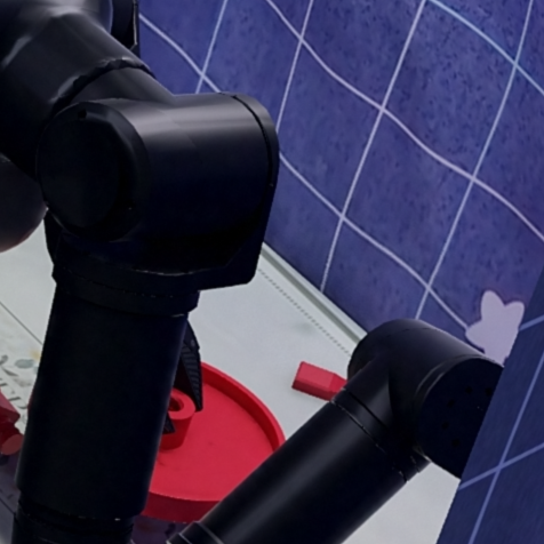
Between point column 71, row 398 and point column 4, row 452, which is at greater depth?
point column 4, row 452
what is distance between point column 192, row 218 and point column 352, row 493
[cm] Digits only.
24
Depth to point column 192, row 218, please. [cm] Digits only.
200
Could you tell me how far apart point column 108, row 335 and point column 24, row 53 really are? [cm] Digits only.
18
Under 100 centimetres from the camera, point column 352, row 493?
Nope.
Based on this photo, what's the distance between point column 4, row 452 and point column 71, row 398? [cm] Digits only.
48
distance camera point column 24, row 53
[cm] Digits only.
202
